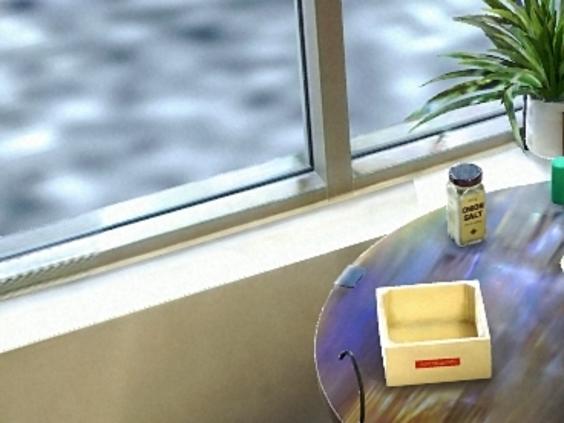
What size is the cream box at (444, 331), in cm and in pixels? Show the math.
Actual size ~ 13.5 cm
Endpoints: (380, 337), (488, 328)
Apparent size = sqrt((488 - 380)**2 + (337 - 328)**2) = 108 px
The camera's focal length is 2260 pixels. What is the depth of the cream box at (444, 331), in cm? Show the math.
Distance from the camera = focal length * actual size / apparent size = 2260 * 13.5 / 108 = 282.5 cm
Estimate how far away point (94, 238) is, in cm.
340.2
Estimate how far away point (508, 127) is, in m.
3.636
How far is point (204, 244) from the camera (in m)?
3.447
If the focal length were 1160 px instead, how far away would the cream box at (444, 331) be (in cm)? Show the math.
Distance from the camera = focal length * actual size / apparent size = 1160 * 13.5 / 108 = 145.0 cm
